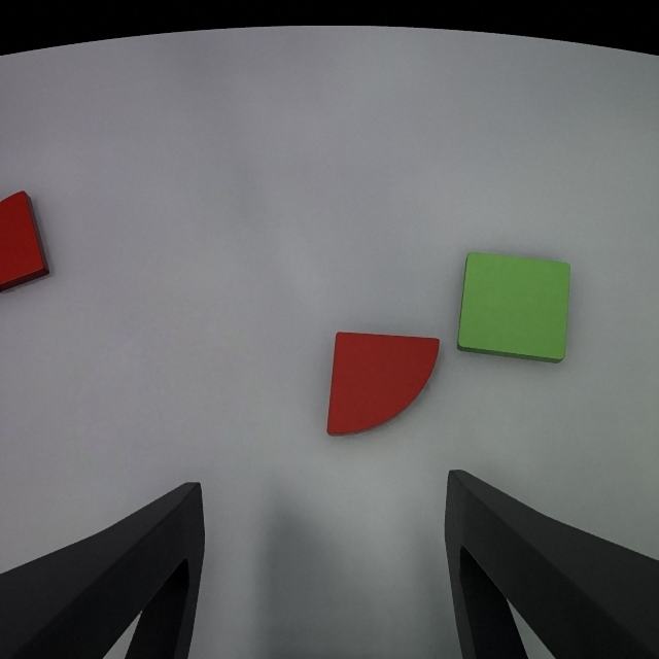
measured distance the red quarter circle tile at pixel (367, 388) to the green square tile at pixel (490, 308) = 36 mm
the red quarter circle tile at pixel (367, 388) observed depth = 167 mm
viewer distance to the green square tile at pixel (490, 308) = 171 mm
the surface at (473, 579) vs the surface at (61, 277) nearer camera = The surface at (473, 579)
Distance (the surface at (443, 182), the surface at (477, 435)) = 67 mm
